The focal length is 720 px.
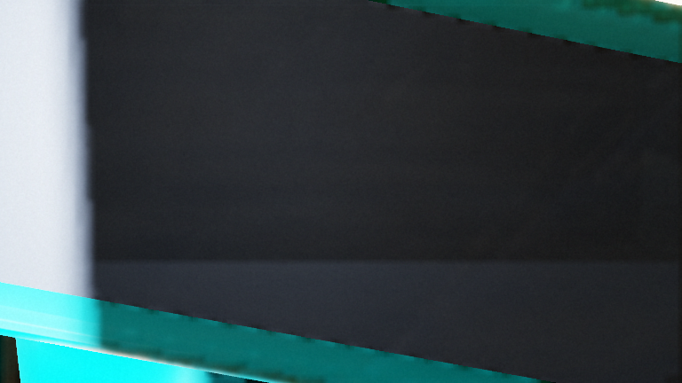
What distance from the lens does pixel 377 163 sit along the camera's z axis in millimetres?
25

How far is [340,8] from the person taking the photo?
0.97 inches

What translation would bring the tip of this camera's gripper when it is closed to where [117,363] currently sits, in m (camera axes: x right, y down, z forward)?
(-0.012, 0.002, -0.042)

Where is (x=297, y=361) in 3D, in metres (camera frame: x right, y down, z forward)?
(-0.002, 0.006, 0.026)

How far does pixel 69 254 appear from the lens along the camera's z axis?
0.025 m

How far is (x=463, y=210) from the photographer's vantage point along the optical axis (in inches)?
1.00

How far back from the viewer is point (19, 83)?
2.5 centimetres

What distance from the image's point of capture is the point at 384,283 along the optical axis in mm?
26

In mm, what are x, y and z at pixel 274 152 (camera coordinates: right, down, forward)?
(-2, -1, 25)

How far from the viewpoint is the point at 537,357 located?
0.085 feet

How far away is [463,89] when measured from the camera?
0.025 metres

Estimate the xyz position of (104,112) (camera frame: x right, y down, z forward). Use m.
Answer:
(-0.008, -0.003, 0.025)

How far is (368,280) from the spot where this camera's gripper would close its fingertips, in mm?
59

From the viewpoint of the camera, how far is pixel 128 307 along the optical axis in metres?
0.026

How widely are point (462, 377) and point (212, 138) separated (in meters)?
0.012

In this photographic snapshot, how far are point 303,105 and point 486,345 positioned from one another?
1.1cm
